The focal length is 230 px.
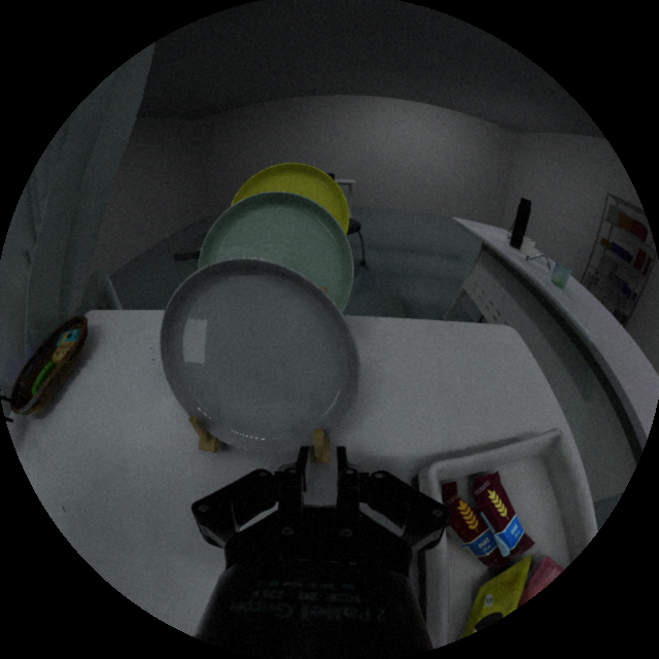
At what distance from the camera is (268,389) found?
19.8 cm

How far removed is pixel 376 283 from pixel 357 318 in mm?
1673

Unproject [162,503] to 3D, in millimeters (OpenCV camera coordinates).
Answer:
(-185, 191, 156)

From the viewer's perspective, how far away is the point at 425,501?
0.09m

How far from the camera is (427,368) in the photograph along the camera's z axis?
31.5cm

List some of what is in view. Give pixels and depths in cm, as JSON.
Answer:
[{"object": "brown wicker basket", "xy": [72, 321], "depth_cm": 34.5}, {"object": "grey plate", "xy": [245, 378], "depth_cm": 19.5}, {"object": "wooden plate rack", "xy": [320, 450], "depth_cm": 18.6}, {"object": "black cylinder", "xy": [519, 226], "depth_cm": 70.9}]

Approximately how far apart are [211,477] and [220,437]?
0.06 m

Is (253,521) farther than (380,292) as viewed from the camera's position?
No

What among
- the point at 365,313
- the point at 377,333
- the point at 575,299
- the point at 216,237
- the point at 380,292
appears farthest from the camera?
the point at 380,292

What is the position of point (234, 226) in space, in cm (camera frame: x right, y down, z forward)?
(-11.2, -12.2, 23.8)

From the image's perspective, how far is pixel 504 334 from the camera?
36.9cm

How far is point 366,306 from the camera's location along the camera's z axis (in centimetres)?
171.7

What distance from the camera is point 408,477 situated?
198mm

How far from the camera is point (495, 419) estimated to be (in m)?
0.24

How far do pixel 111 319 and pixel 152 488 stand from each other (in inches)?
19.66

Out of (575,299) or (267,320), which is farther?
(575,299)

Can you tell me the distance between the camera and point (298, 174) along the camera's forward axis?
294mm

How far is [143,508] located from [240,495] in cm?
19.9
